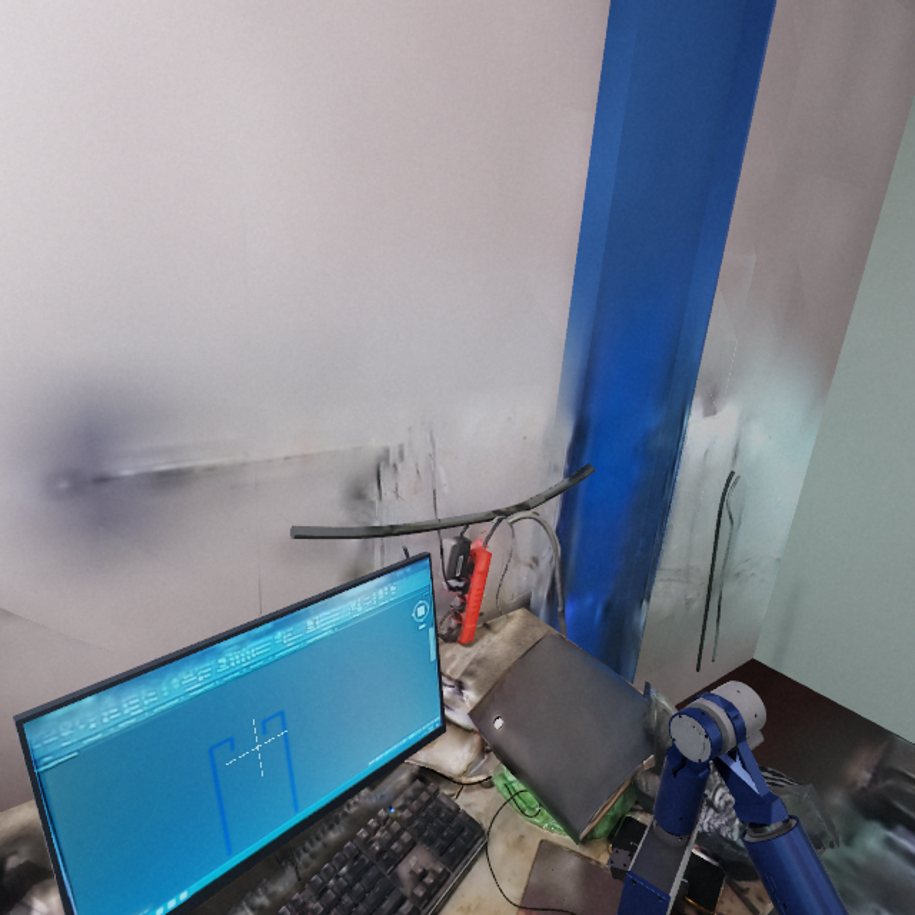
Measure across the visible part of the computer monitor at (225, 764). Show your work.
Real size: about 48.2 cm
Opposite edges: (44, 837), (441, 678)
Size in pixels = sqrt((441 - 44)^2 + (837 - 678)^2) = 428 px
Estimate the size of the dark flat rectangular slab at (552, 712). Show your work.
Real size: about 29.4 cm
Opposite edges: (507, 667), (627, 787)
Size in pixels = sqrt((627 - 507)^2 + (787 - 667)^2) = 170 px
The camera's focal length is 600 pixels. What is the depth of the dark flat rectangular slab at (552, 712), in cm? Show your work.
Distance from the camera = focal length * real size / size in pixels = 600 * 29.4 / 170 = 103.8 cm
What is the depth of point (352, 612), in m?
0.769
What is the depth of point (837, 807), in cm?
187.3
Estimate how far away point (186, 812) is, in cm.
63.6
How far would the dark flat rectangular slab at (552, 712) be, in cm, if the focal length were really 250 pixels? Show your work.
Distance from the camera = focal length * real size / size in pixels = 250 * 29.4 / 170 = 43.2 cm
